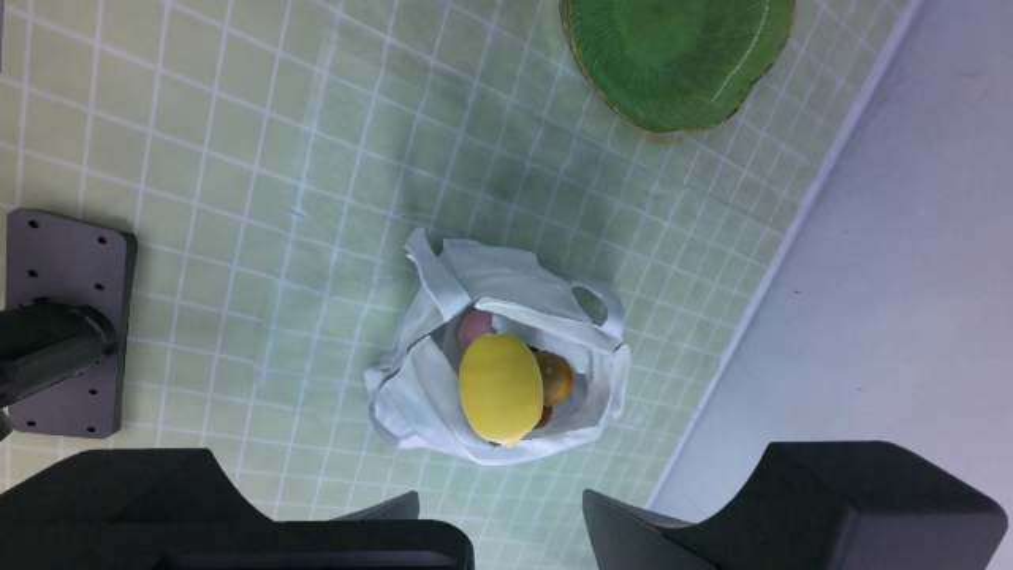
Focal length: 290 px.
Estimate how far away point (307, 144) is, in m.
0.254
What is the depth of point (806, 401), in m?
0.333
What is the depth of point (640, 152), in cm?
31.5
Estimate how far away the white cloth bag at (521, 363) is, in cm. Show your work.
True span ≈ 18.4 cm
Opposite edges: (400, 336), (626, 387)
Span in pixels = √((626 - 400)² + (387 - 336)²) = 232 px
Distance = focal length × true span / span in pixels = 290 × 18.4 / 232 = 23.0 cm
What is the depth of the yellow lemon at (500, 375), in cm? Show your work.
True span ≈ 7.4 cm
Opposite edges: (500, 332), (500, 442)
Span in pixels = 442 - 332 = 110 px
Distance = focal length × true span / span in pixels = 290 × 7.4 / 110 = 19.5 cm
